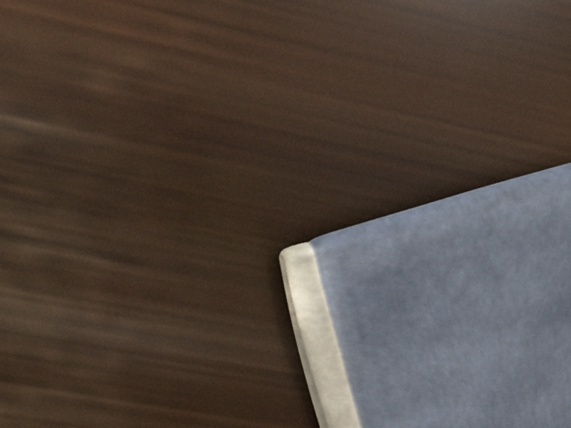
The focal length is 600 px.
Along the camera's viewing axis, pixel (394,383) is 0.261 meters out.
Along the camera's viewing axis, pixel (385,415) is 0.264 meters out.
Along the camera's viewing axis, pixel (560,365) is 0.269 meters out.
